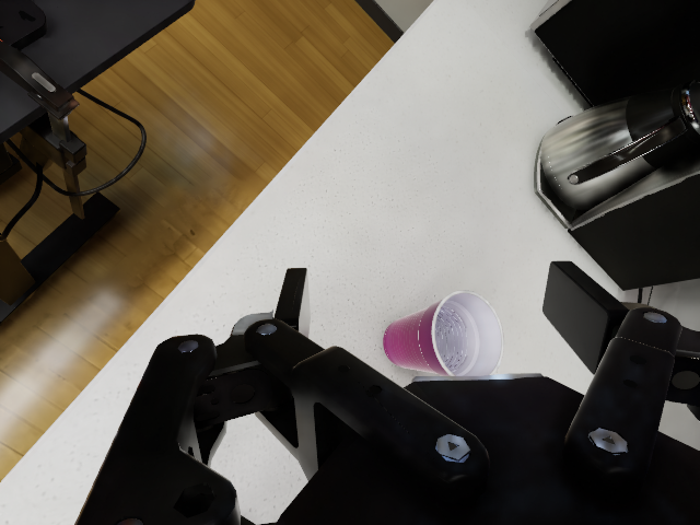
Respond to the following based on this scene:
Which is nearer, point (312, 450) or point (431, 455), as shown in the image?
point (431, 455)

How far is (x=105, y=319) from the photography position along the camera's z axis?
1.155 metres

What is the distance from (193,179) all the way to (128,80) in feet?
1.132

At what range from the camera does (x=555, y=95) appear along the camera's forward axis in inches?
31.52

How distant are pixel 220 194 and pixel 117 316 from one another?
460 mm

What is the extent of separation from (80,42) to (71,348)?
94.1 centimetres

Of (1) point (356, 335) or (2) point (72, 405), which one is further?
(1) point (356, 335)

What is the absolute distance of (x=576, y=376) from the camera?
667 millimetres

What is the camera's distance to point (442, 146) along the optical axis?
0.641 metres

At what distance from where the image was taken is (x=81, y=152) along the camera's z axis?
1.353ft

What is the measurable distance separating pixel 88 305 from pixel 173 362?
1226 millimetres

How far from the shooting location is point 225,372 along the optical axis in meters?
0.106

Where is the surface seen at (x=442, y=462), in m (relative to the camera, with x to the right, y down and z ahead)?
(0.014, 0.031, 0.069)

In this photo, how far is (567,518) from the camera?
67mm

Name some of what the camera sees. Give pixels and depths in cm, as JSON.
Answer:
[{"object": "black coffee maker", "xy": [637, 249], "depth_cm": 68.0}, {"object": "purple plastic cup", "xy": [450, 328], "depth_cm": 50.9}]

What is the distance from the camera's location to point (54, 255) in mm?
1074

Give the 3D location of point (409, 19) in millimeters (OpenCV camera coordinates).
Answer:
(236, -965, 1754)

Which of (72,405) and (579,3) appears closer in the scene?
(72,405)
